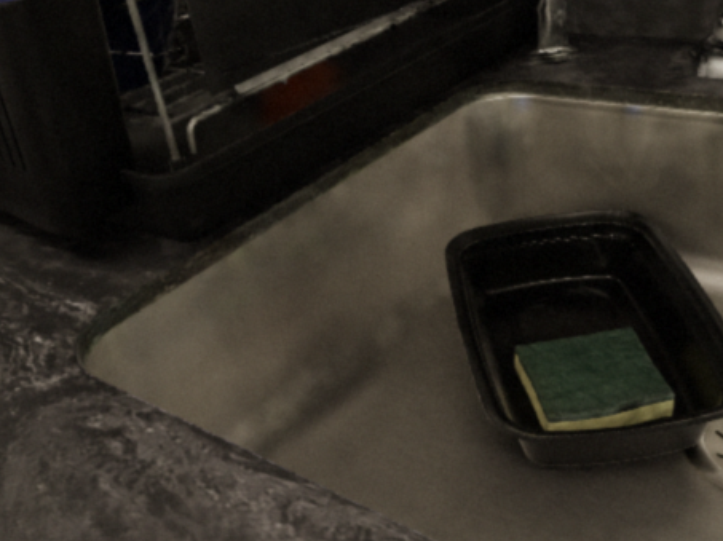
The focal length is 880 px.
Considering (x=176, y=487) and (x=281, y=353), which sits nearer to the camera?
(x=176, y=487)

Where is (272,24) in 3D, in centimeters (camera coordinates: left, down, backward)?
(5.0, -13.8, -49.4)

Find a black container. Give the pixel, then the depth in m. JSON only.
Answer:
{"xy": [642, 291], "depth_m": 0.608}

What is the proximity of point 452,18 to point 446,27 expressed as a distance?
30 mm

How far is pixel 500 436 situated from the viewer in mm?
535

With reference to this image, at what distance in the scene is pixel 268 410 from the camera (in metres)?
0.57

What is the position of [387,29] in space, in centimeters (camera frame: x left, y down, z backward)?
(-1.7, -15.9, -57.8)

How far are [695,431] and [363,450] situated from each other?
0.19 meters

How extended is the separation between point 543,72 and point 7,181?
0.38 metres

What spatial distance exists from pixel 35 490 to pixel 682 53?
1.743ft

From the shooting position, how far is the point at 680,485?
48.0 cm

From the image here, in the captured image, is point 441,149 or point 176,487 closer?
point 176,487

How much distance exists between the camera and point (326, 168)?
1.828 ft

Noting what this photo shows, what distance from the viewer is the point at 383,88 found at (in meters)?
0.57

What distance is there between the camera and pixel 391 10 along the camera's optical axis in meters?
0.57

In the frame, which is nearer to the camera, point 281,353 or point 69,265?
point 69,265

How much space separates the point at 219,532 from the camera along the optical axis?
29.8 cm

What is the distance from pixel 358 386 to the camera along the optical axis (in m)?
0.60

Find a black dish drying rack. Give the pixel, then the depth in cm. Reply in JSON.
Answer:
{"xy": [332, 106], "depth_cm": 53.6}
